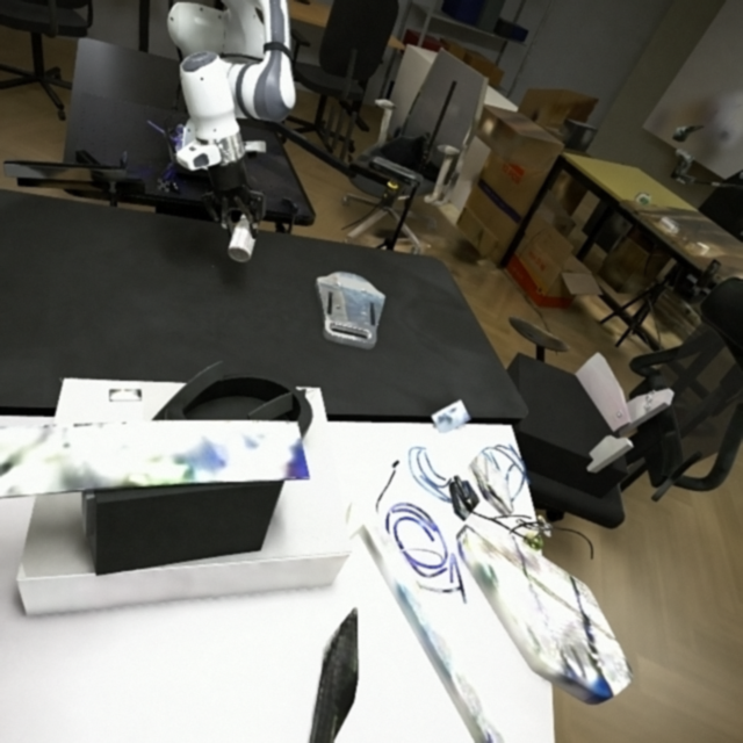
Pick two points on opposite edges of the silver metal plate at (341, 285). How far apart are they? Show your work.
Physical span ≈ 15.9 cm
Edges: (319, 303), (380, 315)
Apparent span = sqrt((380 - 319)^2 + (315 - 303)^2) = 62 px
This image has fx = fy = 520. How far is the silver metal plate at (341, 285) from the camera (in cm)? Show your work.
Distance from the camera = focal length * physical span / apparent span = 520 * 15.9 / 62 = 133.4 cm
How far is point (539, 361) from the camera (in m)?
1.691
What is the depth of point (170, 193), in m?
1.450
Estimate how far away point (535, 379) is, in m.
1.613
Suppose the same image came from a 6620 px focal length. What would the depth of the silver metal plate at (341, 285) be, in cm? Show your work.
Distance from the camera = focal length * physical span / apparent span = 6620 * 15.9 / 62 = 1697.7 cm
